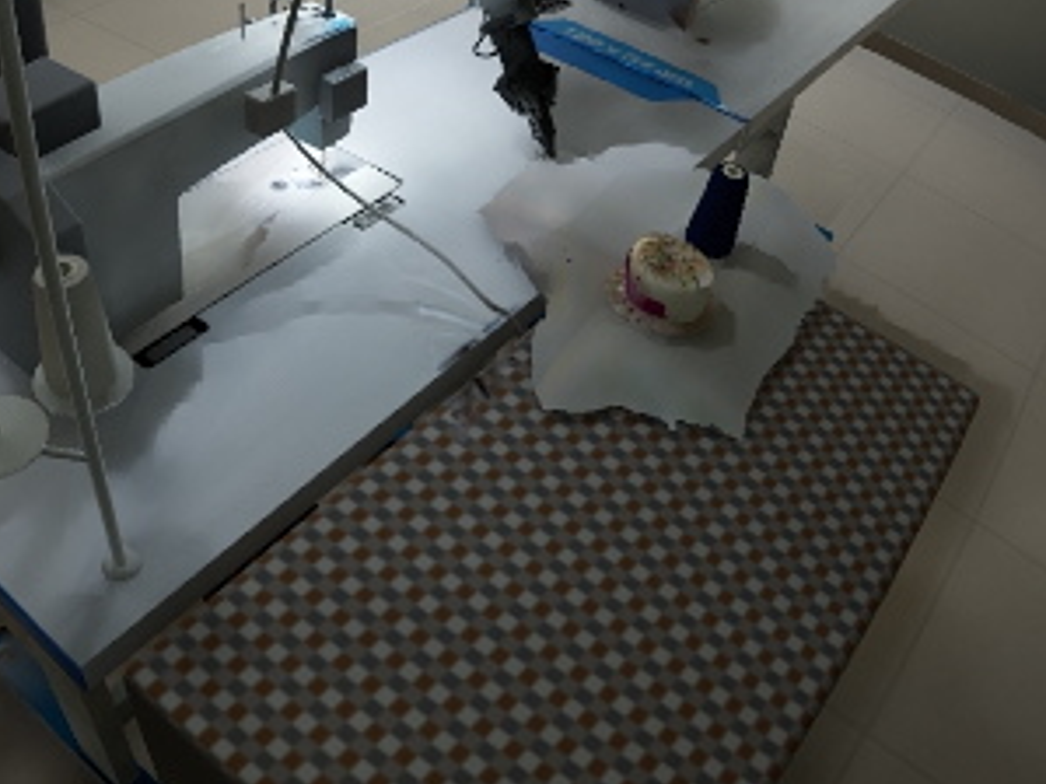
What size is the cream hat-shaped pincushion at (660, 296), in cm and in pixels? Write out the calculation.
True size ~ 10.0 cm
Edges: (645, 328), (687, 245)
Apparent size = sqrt((687 - 645)**2 + (328 - 245)**2) = 93 px
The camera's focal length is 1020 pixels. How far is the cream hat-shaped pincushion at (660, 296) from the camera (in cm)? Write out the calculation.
Distance from the camera = focal length * true size / apparent size = 1020 * 10.0 / 93 = 109.7 cm
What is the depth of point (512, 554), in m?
0.882
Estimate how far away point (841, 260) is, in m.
2.470
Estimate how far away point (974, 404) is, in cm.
104.6
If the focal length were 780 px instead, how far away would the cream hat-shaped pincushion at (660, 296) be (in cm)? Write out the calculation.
Distance from the camera = focal length * true size / apparent size = 780 * 10.0 / 93 = 83.9 cm
